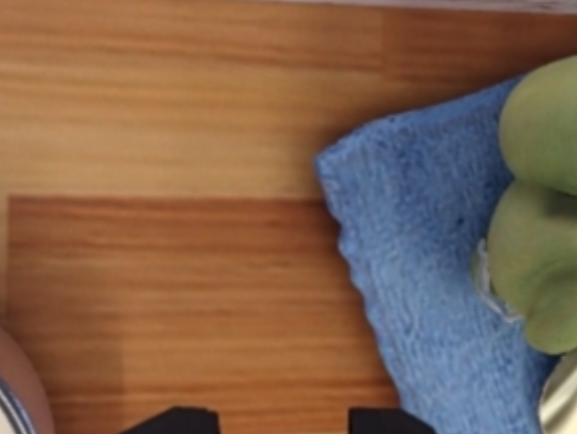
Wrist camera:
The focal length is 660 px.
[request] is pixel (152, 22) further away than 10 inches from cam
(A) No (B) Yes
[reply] (A) No
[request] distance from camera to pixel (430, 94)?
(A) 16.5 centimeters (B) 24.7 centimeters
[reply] (A) 16.5 centimeters
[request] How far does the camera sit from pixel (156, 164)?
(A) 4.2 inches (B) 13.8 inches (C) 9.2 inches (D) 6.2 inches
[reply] (D) 6.2 inches
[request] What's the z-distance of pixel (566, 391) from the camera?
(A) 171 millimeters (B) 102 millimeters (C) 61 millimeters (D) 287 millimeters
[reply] (A) 171 millimeters
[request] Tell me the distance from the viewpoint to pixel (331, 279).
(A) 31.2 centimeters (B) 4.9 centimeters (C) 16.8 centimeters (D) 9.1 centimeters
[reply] (C) 16.8 centimeters
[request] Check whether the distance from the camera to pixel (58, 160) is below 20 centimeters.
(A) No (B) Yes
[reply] (B) Yes
